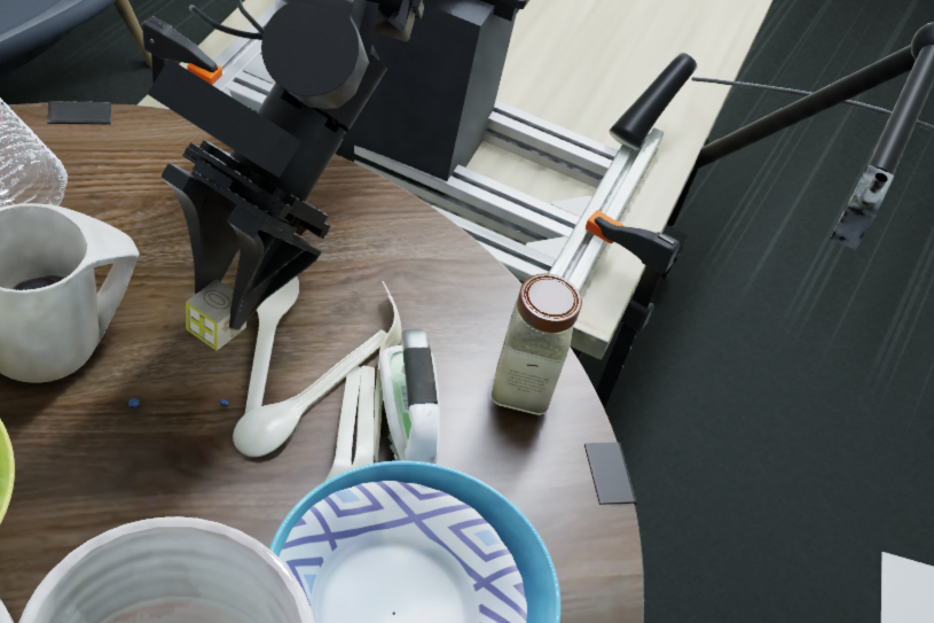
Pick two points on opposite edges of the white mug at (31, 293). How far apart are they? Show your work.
Physical span ≈ 12.1 cm
Opposite edges: (1, 372), (66, 208)
Span in pixels = √((66 - 1)² + (372 - 208)²) = 176 px
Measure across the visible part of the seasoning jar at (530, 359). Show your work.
Physical span ≈ 4.5 cm
Opposite edges: (501, 351), (562, 369)
Span in pixels = √((562 - 501)² + (369 - 351)²) = 64 px
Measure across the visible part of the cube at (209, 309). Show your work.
Physical span ≈ 4.0 cm
Opposite edges: (196, 293), (232, 338)
Span in pixels = √((232 - 196)² + (338 - 293)²) = 58 px
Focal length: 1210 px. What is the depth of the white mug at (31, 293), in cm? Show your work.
Distance from the camera = focal length · physical span / span in pixels = 1210 · 12.1 / 176 = 83.2 cm
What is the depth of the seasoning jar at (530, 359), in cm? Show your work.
Distance from the camera = focal length · physical span / span in pixels = 1210 · 4.5 / 64 = 85.1 cm
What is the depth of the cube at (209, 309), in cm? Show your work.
Distance from the camera = focal length · physical span / span in pixels = 1210 · 4.0 / 58 = 83.4 cm
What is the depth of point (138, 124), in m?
1.015
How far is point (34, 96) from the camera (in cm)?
247.8
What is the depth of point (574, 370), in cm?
91.9
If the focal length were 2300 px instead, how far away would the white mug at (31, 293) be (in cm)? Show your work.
Distance from the camera = focal length · physical span / span in pixels = 2300 · 12.1 / 176 = 158.1 cm
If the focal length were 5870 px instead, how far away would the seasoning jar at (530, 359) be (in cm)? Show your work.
Distance from the camera = focal length · physical span / span in pixels = 5870 · 4.5 / 64 = 412.7 cm
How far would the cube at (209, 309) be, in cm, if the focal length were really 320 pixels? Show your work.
Distance from the camera = focal length · physical span / span in pixels = 320 · 4.0 / 58 = 22.1 cm
